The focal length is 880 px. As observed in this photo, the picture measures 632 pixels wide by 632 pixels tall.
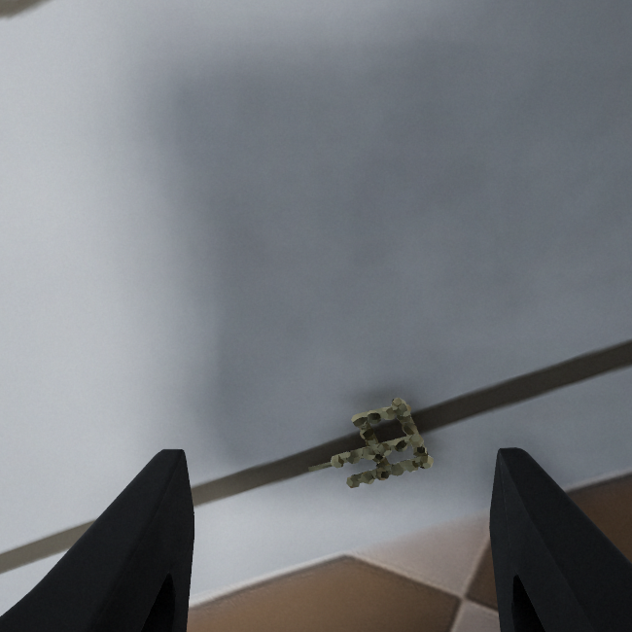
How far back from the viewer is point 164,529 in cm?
9.6

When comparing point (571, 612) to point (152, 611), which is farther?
point (152, 611)

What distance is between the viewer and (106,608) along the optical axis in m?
0.076

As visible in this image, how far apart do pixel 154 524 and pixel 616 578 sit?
45mm

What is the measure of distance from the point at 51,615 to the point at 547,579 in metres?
0.045

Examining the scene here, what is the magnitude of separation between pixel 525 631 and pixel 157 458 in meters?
0.046

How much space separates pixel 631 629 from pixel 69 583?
48mm

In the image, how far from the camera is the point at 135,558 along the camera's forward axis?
85 mm

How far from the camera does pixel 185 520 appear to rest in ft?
0.358

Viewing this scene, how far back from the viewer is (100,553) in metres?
0.083

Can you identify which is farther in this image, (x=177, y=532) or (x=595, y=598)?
(x=177, y=532)

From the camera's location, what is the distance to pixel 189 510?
0.367ft

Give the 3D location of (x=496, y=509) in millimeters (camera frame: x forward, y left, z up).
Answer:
(110, -22, -24)

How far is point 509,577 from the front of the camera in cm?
10.3

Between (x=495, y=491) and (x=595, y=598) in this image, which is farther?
(x=495, y=491)

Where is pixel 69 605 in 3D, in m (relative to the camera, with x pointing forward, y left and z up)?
(0.075, 0.021, -0.025)

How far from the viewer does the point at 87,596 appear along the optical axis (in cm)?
7.6
